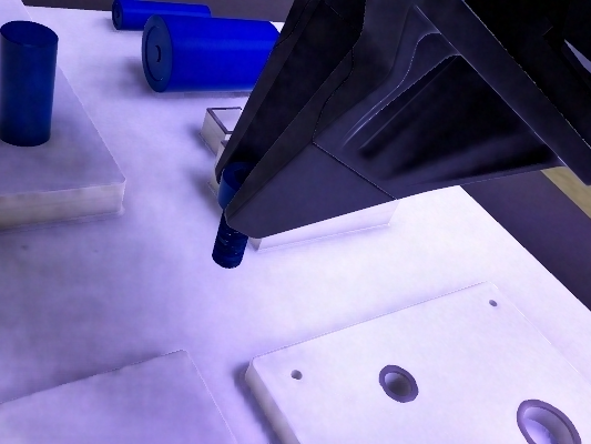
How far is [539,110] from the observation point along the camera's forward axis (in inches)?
3.84

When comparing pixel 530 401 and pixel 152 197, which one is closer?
pixel 530 401

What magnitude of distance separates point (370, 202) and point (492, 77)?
2.04 inches

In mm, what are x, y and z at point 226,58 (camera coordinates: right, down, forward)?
(-30, -72, 272)

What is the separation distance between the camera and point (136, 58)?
295 mm

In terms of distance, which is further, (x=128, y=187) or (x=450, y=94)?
(x=128, y=187)

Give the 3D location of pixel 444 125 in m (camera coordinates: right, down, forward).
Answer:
(0.031, -0.020, 0.125)

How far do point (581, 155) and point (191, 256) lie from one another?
0.133 meters

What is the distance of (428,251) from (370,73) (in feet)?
0.495

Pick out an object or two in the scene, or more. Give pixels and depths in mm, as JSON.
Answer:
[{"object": "large blue cylinder", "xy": [169, 49], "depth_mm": 259}, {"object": "blue peg", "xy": [23, 52], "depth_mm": 181}]

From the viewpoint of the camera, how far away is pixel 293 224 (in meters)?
0.144

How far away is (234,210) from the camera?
0.461 ft

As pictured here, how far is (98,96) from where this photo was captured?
261 mm

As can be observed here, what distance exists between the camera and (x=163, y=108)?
26.9cm

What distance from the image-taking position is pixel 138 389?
6.04 inches

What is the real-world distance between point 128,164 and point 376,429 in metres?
0.133

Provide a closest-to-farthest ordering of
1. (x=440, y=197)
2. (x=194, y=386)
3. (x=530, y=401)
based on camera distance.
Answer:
(x=194, y=386) < (x=530, y=401) < (x=440, y=197)

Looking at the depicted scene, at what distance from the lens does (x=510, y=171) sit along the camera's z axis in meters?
0.126
